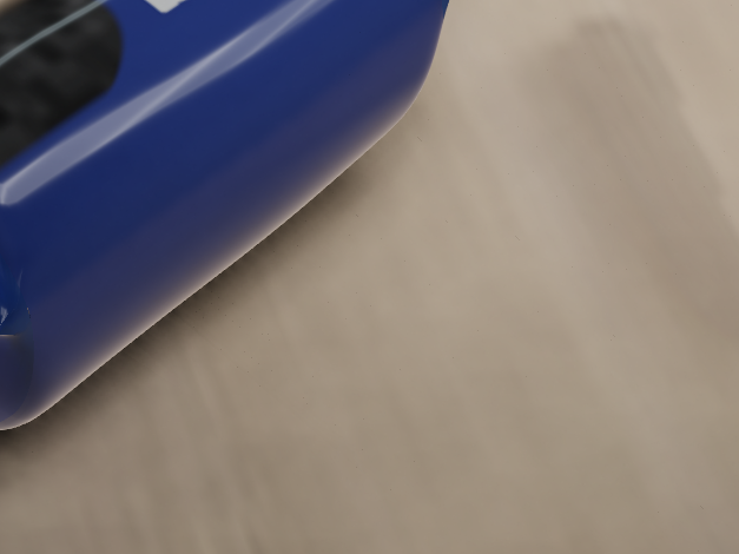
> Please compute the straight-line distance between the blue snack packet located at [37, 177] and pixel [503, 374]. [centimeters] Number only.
7.8
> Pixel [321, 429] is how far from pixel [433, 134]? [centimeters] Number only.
5.9
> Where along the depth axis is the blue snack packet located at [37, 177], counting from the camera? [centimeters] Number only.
35.3
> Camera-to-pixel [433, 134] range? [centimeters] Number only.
42.6
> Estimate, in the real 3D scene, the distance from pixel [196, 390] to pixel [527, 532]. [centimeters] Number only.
4.8
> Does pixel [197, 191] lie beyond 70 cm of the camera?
no
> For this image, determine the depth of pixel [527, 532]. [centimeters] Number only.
38.0
